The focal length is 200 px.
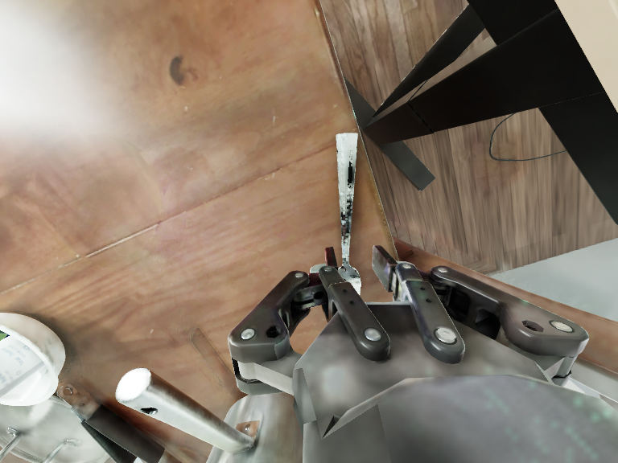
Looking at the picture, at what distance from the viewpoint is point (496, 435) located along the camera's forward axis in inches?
1.16

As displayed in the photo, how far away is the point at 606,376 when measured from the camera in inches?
3.73

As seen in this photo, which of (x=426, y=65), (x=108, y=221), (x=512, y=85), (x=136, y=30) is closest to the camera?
(x=136, y=30)

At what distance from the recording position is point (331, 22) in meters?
0.735

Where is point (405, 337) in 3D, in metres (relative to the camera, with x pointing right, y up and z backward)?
(0.038, -0.041, -0.076)

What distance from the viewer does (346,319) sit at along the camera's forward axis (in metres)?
0.079

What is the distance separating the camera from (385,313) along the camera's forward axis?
0.291 ft

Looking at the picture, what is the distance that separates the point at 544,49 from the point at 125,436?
673mm

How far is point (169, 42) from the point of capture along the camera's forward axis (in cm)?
15.1

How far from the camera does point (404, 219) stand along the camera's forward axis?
97.3cm

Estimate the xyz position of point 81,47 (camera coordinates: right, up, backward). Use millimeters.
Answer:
(-176, 143, -153)

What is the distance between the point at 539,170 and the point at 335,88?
49.69 inches

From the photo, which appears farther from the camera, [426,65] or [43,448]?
[426,65]

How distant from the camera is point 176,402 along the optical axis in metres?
0.134

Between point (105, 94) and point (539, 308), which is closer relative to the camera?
point (539, 308)

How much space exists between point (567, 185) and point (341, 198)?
1379 mm

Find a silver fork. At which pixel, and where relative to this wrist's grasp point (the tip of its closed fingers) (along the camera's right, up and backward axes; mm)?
(348,148), offset (-3, 93, 2)
